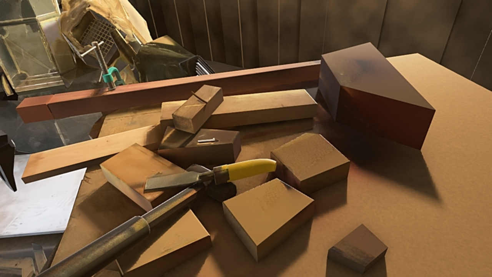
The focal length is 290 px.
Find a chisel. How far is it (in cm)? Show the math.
Pixel: (227, 176)
Opposite edges: (144, 188), (276, 164)
Apparent size = sqrt((276 - 144)**2 + (188 - 164)**2) = 134 px
Actual size ~ 21.4 cm
Distance from the camera = focal length * actual size / apparent size = 290 * 21.4 / 134 = 46.3 cm
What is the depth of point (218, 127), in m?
0.627
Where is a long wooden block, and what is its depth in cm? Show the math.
Pixel: (291, 109)
Opposite edges: (212, 113), (315, 101)
Apparent size = sqrt((315 - 212)**2 + (113 - 101)**2) = 104 px
Actual size ~ 23.3 cm
Distance from the camera = focal length * actual size / apparent size = 290 * 23.3 / 104 = 65.0 cm
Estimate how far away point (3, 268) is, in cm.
124.0
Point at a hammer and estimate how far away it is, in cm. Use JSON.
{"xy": [103, 251], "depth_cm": 32.4}
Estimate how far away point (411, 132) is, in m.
0.551
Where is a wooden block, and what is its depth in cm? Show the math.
Pixel: (196, 115)
Opposite edges: (188, 99), (209, 117)
Apparent size = sqrt((209 - 188)**2 + (117 - 99)**2) = 28 px
Actual size ~ 5.6 cm
Distance from the camera = focal length * actual size / apparent size = 290 * 5.6 / 28 = 58.0 cm
